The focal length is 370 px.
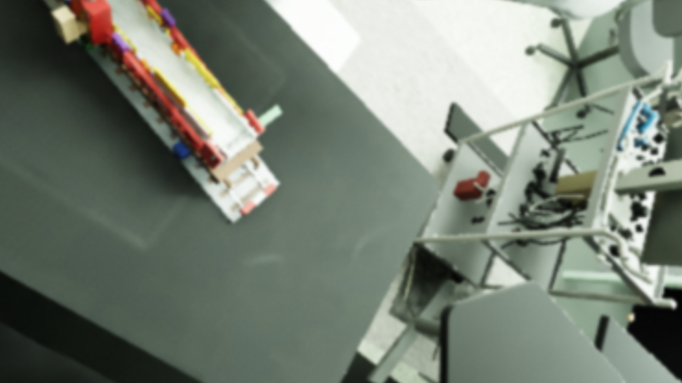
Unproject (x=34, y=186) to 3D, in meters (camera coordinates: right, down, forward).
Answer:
(-0.416, -0.005, 0.471)

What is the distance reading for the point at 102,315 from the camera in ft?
1.584

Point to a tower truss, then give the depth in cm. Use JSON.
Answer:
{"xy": [104, 32], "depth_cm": 47.0}

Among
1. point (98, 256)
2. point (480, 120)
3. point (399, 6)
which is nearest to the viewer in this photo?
point (98, 256)

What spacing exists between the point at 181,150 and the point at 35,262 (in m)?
0.244

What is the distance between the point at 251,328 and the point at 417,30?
5.605 feet

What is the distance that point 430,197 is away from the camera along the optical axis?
0.843 m

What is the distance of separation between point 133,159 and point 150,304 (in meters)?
0.221

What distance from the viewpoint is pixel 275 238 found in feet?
2.088

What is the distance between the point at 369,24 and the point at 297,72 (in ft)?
3.784

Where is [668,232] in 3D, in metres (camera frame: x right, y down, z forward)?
(0.779, 0.107, 0.923)

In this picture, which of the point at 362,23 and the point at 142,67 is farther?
the point at 362,23

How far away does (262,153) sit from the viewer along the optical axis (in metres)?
0.649

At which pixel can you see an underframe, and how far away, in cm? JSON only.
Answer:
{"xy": [229, 168], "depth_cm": 55.1}

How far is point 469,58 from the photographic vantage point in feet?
6.751

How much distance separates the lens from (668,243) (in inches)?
35.91

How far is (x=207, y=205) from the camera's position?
58.5cm

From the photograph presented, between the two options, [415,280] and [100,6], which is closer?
[100,6]

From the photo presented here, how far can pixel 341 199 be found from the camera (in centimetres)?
72.0
